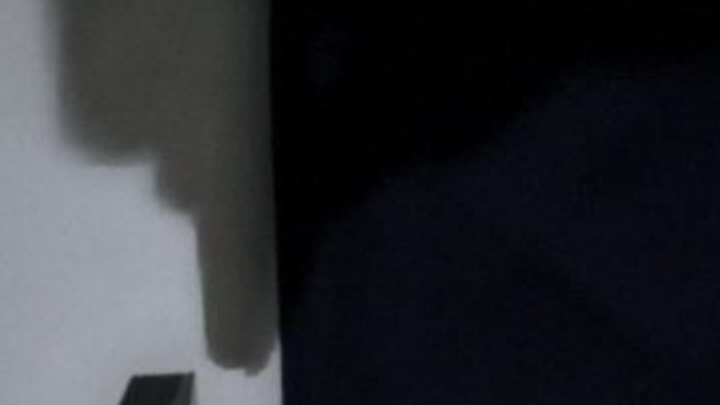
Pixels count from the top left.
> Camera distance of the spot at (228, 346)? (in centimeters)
17.9
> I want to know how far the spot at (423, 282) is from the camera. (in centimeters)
16.6
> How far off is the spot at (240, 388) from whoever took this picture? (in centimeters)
18.1
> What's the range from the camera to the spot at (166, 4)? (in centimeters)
16.6
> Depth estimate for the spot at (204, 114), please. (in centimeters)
17.0
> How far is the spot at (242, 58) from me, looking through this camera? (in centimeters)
16.7
